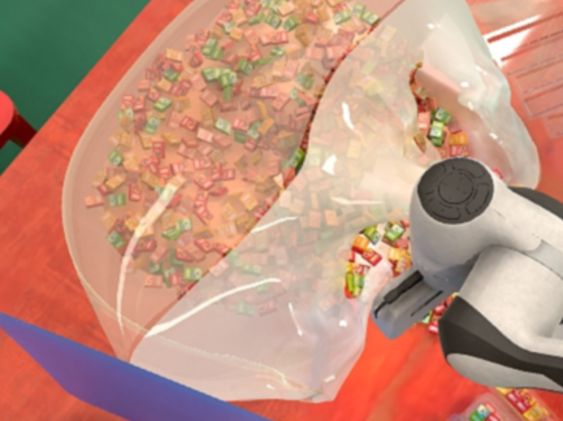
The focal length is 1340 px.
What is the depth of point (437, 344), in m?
1.800
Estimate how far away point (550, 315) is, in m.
1.220
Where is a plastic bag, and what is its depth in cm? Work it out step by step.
Position in the image: (252, 90)
Edge pixels: (153, 40), (391, 267)
Size in pixels = √((391 − 153)² + (267 − 40)²) = 329 px
True size ≈ 47.3 cm
Depth = focal length × true size ÷ size in pixels = 1340 × 47.3 ÷ 329 = 192.7 cm
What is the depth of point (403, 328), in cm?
140.8
